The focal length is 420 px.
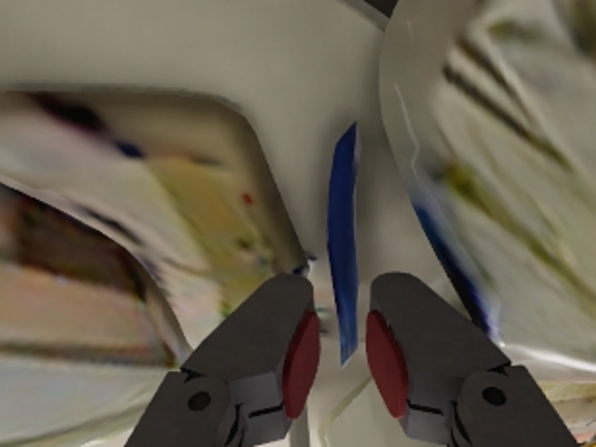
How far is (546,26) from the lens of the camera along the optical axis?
0.141m

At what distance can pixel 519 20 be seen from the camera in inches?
5.44

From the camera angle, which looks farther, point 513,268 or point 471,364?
point 513,268

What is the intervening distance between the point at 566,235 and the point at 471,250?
1.68 inches

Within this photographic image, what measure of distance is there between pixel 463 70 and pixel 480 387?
10.2 centimetres

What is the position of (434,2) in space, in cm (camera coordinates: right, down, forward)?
(4.2, -6.3, 12.8)

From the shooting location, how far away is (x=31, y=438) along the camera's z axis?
0.149 metres

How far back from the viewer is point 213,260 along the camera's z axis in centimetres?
16.3

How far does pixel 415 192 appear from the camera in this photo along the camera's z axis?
150 mm

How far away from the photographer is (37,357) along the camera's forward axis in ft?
0.468

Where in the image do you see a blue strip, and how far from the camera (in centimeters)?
(339, 235), 15.5 centimeters

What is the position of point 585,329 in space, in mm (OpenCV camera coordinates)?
(134, 50, 175)

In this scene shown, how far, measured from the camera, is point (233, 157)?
147 mm

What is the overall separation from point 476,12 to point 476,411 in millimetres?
118

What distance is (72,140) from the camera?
5.14 inches

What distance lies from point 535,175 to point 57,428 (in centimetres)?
20.3
